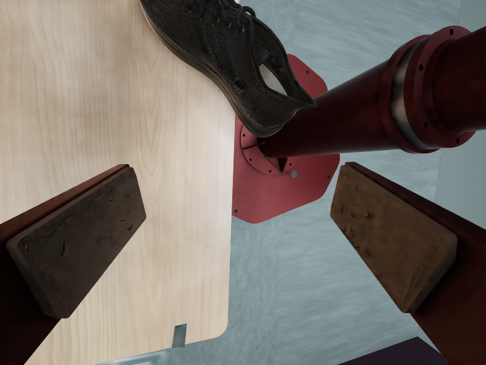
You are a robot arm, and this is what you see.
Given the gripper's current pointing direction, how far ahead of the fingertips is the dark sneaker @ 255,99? Roughly 19.3 centimeters.
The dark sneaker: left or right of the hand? Right.
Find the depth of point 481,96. Roughly 16.9 centimeters.
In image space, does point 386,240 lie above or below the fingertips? Below.
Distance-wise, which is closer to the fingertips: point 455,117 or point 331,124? Point 455,117.
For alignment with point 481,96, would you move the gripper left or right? Right.
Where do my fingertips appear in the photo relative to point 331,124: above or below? Below.
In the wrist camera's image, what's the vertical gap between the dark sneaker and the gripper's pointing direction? 3.1 centimeters up.
